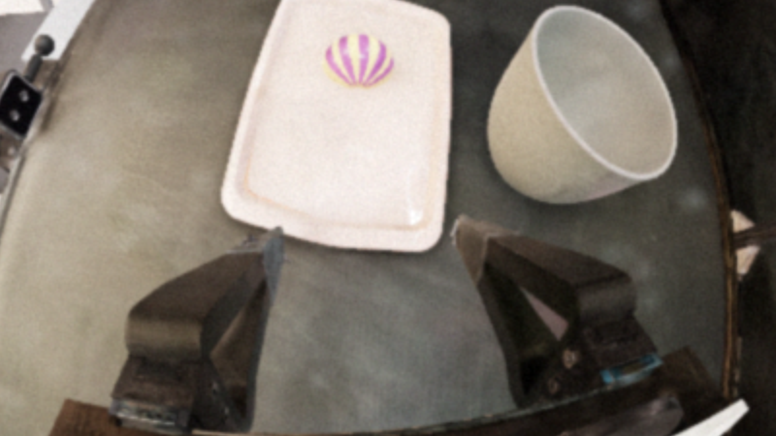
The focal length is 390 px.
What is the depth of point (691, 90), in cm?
36.2
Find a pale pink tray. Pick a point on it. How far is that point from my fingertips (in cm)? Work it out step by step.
Where the fingertips would meet: at (370, 231), depth ≈ 15.2 cm
Pale pink tray: at (319, 186), depth ≈ 26.1 cm
Ahead = object depth - fingertip depth = 26.1 - 15.2 = 10.9 cm
Right of the fingertips ≈ -2.7 cm
Down from the fingertips ≈ -1.8 cm
Distance = sqrt(ahead^2 + right^2 + down^2) = sqrt(10.9^2 + (-2.7)^2 + (-1.8)^2) = 11.4 cm
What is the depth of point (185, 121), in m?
0.269
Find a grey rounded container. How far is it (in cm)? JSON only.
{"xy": [594, 138], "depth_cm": 26.6}
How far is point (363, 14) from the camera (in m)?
0.315
